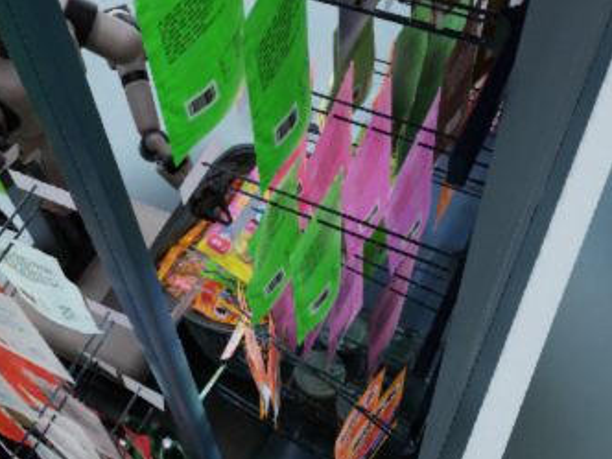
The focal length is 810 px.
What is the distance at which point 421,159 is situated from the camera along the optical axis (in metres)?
1.123

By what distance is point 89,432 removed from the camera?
1291mm

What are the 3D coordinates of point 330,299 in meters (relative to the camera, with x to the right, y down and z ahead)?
(0.034, 0.098, 1.156)

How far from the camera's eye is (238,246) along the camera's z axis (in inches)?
70.00

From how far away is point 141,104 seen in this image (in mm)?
1794

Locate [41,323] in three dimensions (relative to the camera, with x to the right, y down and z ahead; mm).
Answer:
(-660, 237, 1983)

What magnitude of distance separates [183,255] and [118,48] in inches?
21.06

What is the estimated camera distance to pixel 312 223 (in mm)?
1010

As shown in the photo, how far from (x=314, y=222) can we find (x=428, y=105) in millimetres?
331

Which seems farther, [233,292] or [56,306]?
[233,292]

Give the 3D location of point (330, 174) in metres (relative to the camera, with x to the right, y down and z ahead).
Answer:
(0.035, -0.078, 1.160)

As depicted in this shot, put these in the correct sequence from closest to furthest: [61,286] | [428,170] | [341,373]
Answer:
[61,286] → [428,170] → [341,373]

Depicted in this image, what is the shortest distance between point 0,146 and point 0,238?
0.322m

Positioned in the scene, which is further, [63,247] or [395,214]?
[63,247]

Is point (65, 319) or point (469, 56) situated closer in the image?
point (65, 319)

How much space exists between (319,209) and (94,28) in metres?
0.742

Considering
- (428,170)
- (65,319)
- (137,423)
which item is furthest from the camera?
(137,423)

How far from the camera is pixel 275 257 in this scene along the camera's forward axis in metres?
1.124

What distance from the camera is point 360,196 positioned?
1141 mm

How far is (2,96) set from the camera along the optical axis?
135.8 centimetres

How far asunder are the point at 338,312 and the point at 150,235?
0.900m

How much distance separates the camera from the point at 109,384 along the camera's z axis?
1989 mm

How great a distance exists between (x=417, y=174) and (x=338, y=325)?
36.3 centimetres
